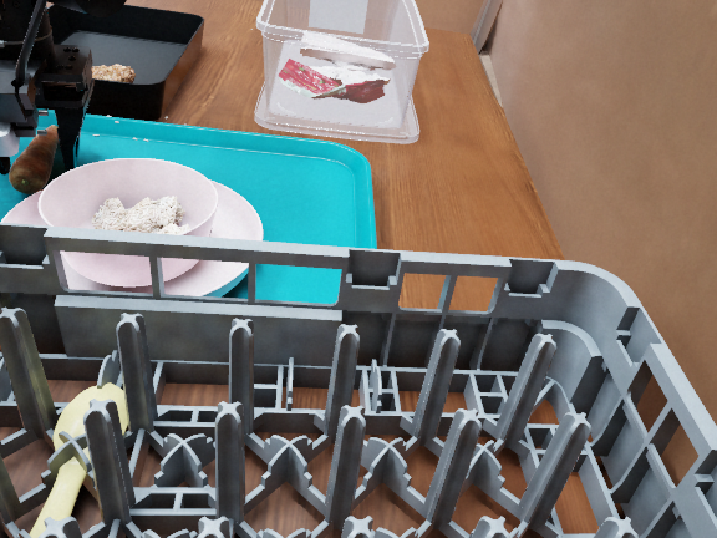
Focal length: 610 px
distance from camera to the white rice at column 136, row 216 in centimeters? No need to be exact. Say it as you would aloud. Forty-eight centimetres
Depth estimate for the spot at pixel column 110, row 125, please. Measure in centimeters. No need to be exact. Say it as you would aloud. Sixty-two centimetres
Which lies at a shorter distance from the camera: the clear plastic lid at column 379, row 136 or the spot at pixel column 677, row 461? The spot at pixel column 677, row 461
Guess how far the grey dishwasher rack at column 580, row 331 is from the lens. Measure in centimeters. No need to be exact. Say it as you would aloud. Thirty-eight centimetres
